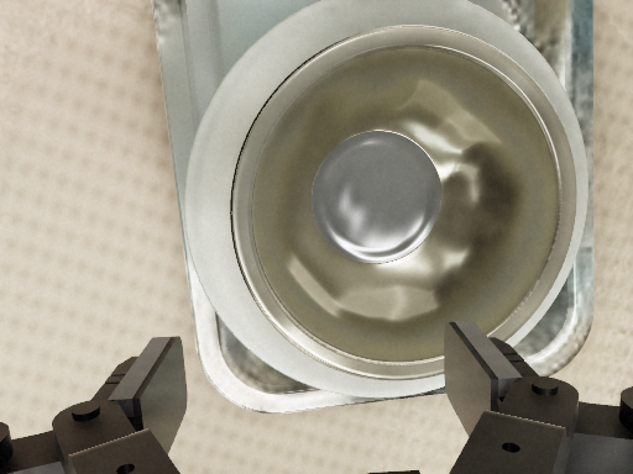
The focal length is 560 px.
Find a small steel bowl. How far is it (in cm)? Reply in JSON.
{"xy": [428, 122], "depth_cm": 25.4}
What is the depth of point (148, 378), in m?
0.121
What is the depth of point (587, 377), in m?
0.304
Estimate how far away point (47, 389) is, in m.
0.263
